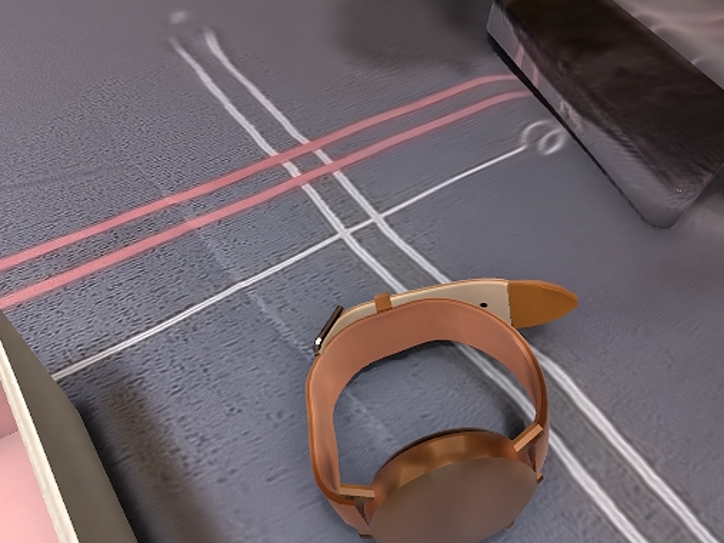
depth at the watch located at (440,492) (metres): 0.109
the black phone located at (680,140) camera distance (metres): 0.210
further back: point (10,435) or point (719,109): point (719,109)
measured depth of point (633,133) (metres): 0.211
